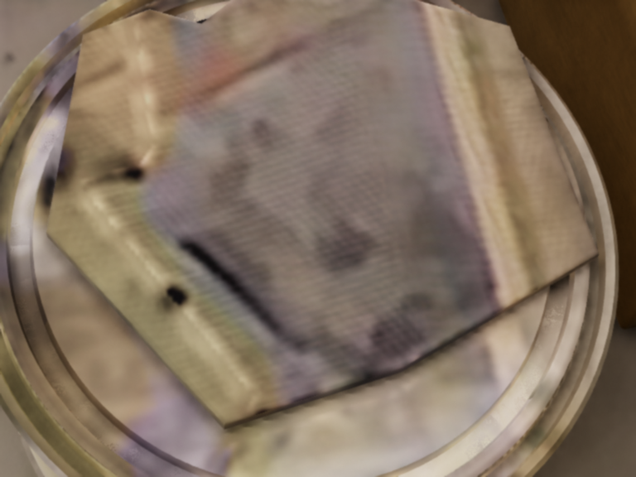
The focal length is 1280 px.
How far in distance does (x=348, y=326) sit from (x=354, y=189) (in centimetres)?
3.4

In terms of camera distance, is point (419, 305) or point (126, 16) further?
point (126, 16)

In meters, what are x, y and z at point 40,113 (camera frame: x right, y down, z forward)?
(-0.066, -0.030, 0.306)

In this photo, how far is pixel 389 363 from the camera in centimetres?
28.5

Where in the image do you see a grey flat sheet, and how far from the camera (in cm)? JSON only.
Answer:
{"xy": [333, 244], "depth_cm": 29.5}

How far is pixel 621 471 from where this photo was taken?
375mm

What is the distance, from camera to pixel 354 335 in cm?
28.7

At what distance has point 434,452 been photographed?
0.930 ft

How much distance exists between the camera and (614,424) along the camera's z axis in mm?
381

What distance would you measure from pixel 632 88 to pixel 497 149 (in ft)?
0.200

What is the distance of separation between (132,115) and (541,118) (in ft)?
0.326

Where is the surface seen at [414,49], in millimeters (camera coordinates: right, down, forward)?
(24, -47, 317)

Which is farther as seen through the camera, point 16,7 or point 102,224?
point 16,7

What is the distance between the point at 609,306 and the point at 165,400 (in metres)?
0.107

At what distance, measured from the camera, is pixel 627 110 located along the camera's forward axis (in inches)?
13.94

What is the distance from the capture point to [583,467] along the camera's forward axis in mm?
375

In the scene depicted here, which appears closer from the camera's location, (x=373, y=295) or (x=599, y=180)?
(x=373, y=295)

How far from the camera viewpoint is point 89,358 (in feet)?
0.931
